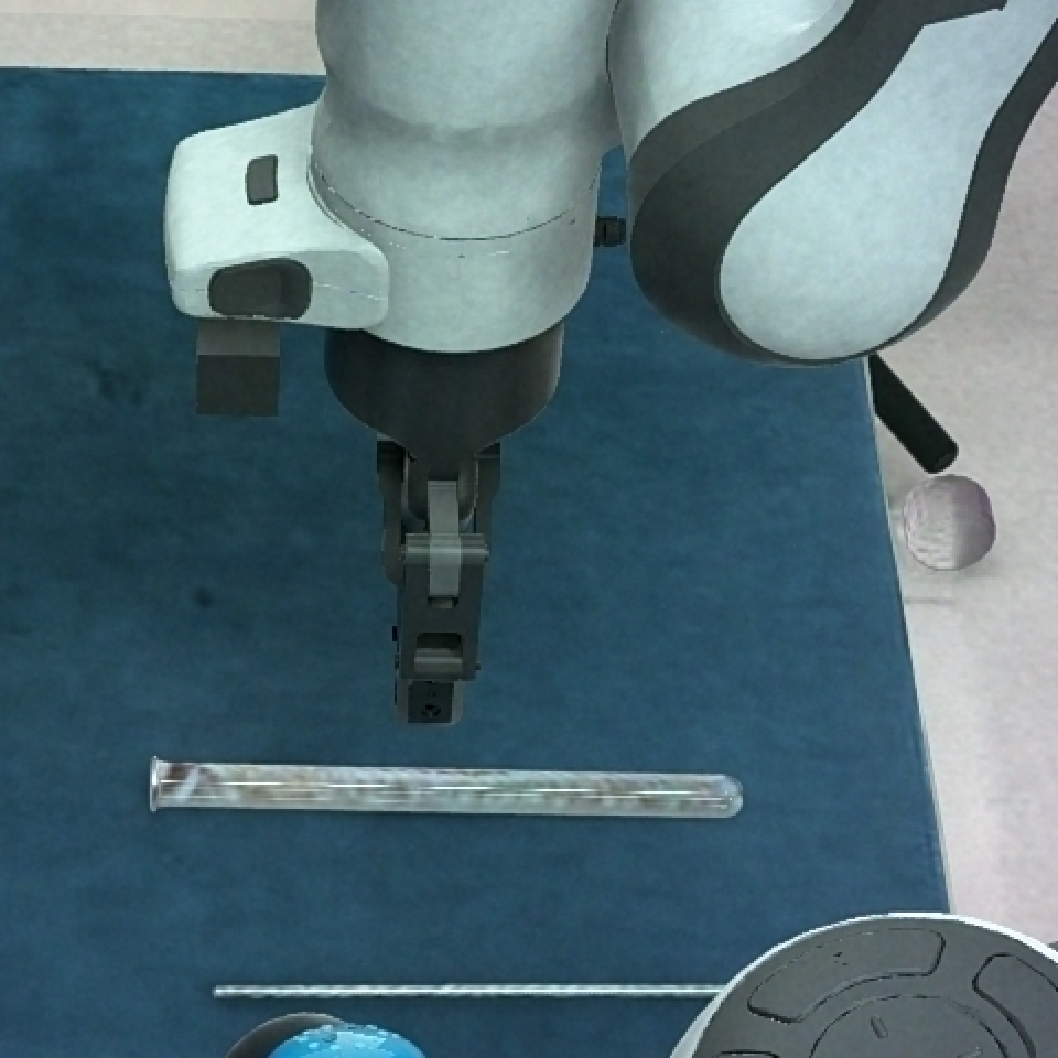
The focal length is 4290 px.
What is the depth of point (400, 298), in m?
1.284
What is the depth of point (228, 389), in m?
1.303
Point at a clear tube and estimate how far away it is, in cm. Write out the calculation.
Location: (166, 779)
Endpoints: (150, 783), (744, 791)
Size in the image = sqrt((744 - 150)**2 + (791 - 783)**2) = 594 px
True size ~ 20.9 cm
Depth = focal length * true size / size in the image = 4290 * 20.9 / 594 = 150.9 cm
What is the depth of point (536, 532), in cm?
161.2
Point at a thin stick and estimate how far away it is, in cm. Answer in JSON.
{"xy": [607, 990], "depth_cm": 145.2}
